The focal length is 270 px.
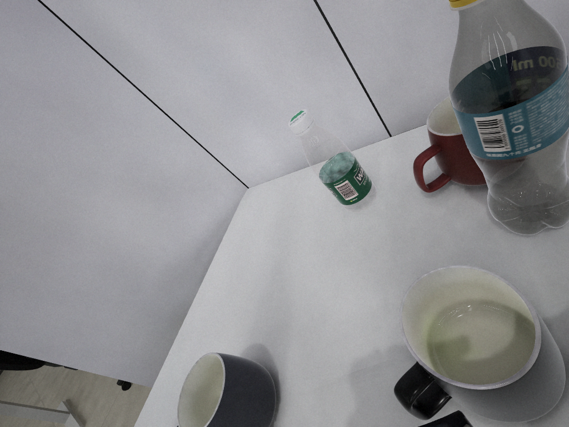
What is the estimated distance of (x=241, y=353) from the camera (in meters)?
0.413

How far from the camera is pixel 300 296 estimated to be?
0.405m

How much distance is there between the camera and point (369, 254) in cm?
37.0

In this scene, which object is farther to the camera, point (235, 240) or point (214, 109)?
point (235, 240)

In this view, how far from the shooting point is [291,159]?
0.613 m

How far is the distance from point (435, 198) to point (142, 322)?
23.44 inches

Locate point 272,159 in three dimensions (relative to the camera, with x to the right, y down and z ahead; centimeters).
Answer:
(-2.8, -12.7, 63.2)

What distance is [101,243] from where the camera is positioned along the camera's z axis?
523 millimetres

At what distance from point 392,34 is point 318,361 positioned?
43.3 centimetres

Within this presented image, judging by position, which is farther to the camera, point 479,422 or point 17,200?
point 17,200

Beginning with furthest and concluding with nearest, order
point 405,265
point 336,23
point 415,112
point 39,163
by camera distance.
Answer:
point 39,163, point 415,112, point 336,23, point 405,265

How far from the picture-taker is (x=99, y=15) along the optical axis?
46.4 centimetres

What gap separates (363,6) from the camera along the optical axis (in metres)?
0.347

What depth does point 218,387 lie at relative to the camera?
361 mm

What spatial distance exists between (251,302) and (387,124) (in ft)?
1.277

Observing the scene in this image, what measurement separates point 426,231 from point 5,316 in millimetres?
649

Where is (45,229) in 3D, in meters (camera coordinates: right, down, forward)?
(-0.416, 0.029, 0.469)
